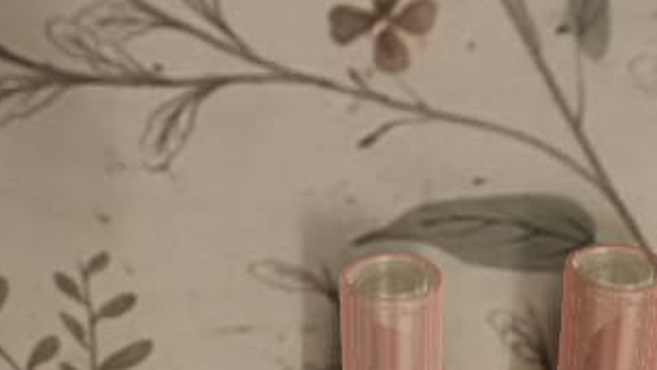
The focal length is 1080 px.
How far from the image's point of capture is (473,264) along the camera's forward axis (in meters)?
0.161

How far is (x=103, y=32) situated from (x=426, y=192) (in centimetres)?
5.0

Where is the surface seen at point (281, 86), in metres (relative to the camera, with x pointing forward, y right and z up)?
(0.152, -0.006, 0.014)

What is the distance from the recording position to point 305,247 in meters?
0.162

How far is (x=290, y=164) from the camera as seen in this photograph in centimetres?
15.7

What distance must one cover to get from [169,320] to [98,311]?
0.035ft

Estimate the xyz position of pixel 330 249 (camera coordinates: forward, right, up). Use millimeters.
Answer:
(162, 0, -10)

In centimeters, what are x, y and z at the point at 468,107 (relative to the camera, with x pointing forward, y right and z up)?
(15.1, 2.0, 1.1)

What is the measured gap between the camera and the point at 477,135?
0.500ft

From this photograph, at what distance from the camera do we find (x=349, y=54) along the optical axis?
0.149m

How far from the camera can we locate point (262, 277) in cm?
16.5

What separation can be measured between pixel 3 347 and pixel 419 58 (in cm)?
8.0

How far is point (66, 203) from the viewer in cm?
16.2

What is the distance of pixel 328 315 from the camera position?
167mm

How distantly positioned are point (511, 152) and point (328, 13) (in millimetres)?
32

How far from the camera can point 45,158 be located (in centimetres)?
15.9
